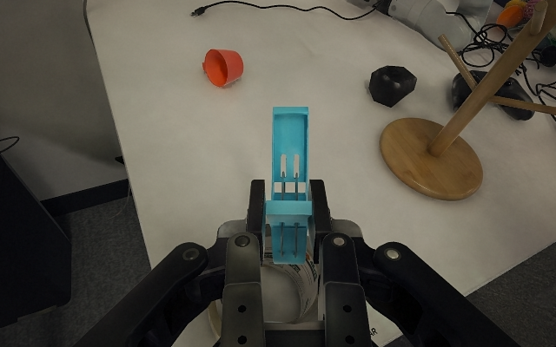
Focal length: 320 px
Looking at the blue peg and the red cup, the camera sits closer to the blue peg.
The estimated width of the red cup is 7 cm.
The distance between the lens and the small black box is 54 cm.
